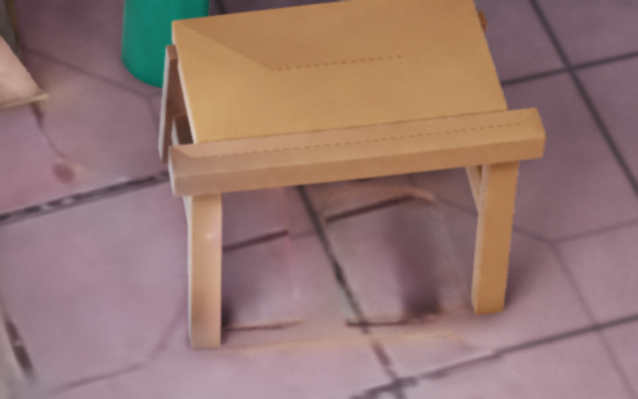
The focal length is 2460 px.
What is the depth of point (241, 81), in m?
2.12
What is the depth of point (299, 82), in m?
2.12
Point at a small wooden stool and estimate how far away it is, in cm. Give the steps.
Position in the image: (317, 75)
Edges: (172, 186), (546, 140)
Size in the image = √((546 - 172)² + (186 - 140)²) = 377 px
Real size ≈ 32.1 cm
Depth = focal length · real size / size in the image = 2460 · 32.1 / 377 = 209.5 cm
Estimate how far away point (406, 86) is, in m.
2.12
